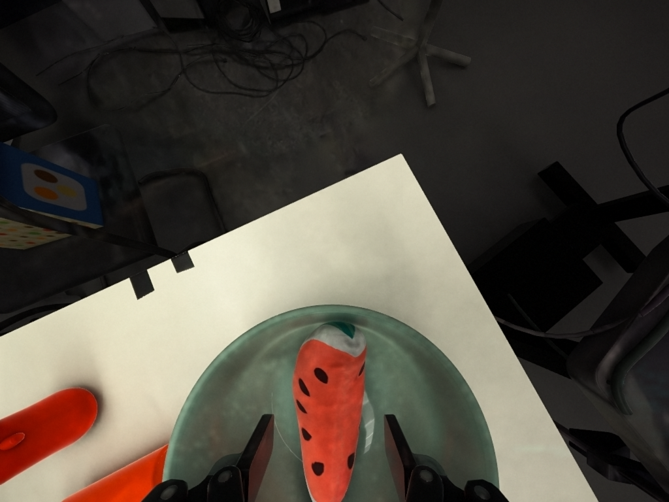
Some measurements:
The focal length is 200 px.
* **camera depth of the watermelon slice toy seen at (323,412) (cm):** 12.7
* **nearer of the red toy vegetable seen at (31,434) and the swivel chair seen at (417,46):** red toy vegetable
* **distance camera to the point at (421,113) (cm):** 108.2
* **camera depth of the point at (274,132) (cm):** 106.1
